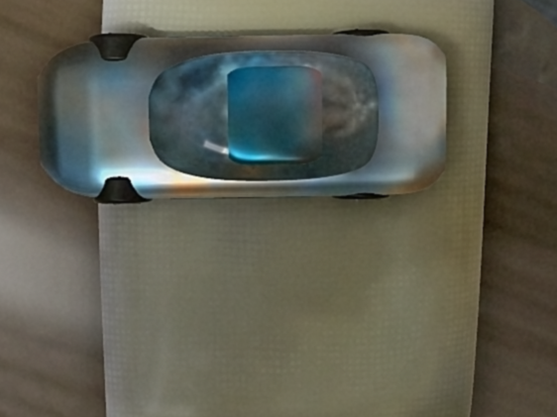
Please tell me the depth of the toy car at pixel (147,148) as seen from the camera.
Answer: 177 mm
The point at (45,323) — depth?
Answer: 205 mm
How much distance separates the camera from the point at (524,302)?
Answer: 210 mm
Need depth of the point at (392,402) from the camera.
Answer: 196 mm
